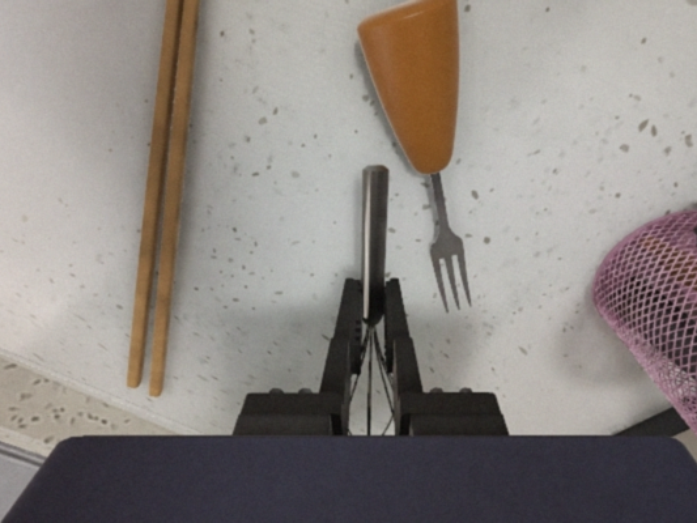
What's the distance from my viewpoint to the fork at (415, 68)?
11.8 centimeters
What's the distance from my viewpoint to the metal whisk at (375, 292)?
14.5 centimeters
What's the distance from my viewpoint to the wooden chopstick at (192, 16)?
13.5 centimeters
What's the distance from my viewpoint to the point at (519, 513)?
6.7 centimeters
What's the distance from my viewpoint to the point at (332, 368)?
11.1 centimeters
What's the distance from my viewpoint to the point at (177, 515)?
7.2 centimeters
